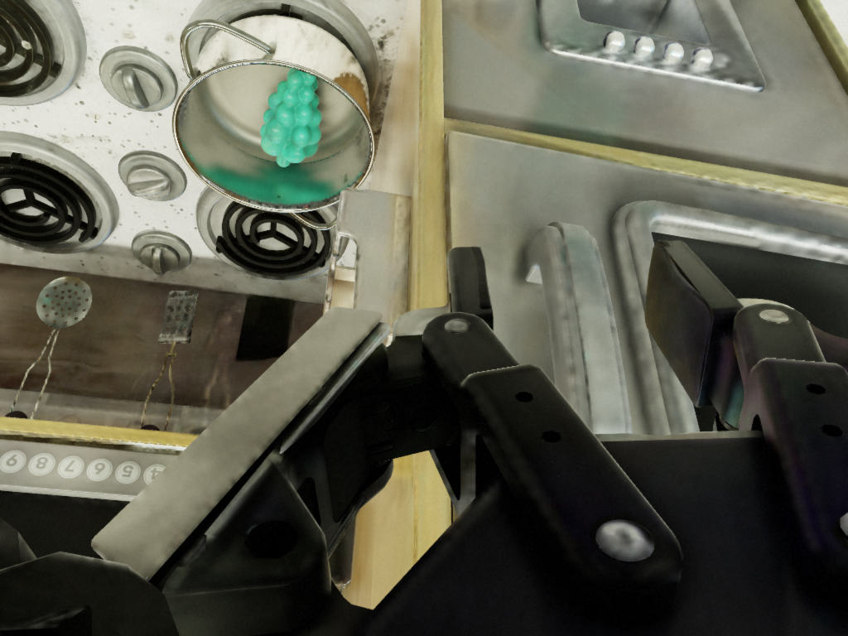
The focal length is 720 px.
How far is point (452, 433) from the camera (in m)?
0.127
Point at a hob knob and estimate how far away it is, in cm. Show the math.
Location: (138, 180)
Opposite edges: (126, 182), (172, 182)
Apparent size = 172 - 126 = 46 px
True size ≈ 3.6 cm
Distance from the camera = focal length × true size / apparent size = 720 × 3.6 / 46 = 56.3 cm
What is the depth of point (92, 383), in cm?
63.7
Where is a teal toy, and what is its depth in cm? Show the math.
Location: (284, 132)
Opposite edges: (264, 113), (319, 124)
Apparent size = √((319 - 264)² + (124 - 113)²) = 56 px
True size ≈ 3.9 cm
Distance from the camera = focal length × true size / apparent size = 720 × 3.9 / 56 = 50.1 cm
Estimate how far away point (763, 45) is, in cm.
45.4
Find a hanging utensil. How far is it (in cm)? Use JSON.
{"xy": [46, 290], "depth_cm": 61.3}
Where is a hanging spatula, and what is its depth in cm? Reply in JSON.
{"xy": [176, 329], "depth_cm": 61.9}
